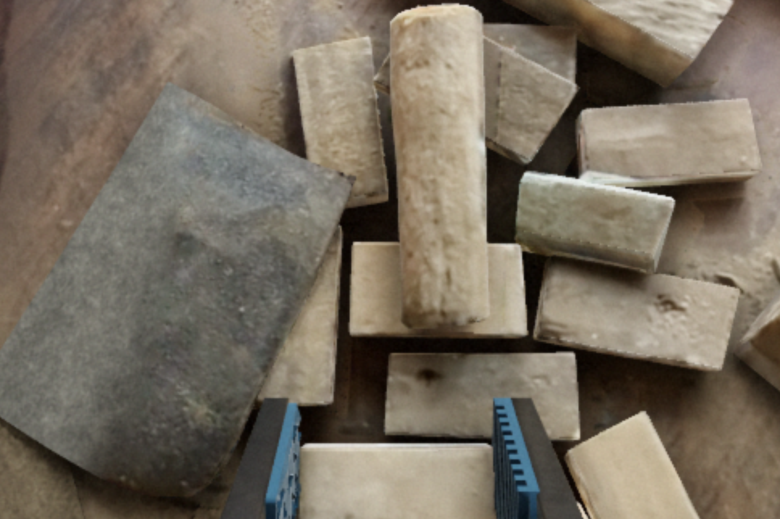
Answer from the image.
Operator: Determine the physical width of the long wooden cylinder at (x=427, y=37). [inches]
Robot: 0.8 in
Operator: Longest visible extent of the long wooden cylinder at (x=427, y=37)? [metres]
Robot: 0.074 m
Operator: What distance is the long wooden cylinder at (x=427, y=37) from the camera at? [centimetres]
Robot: 20.4 cm
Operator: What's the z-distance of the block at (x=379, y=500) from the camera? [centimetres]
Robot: 20.4 cm
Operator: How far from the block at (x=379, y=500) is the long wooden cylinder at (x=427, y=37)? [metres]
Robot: 0.108 m
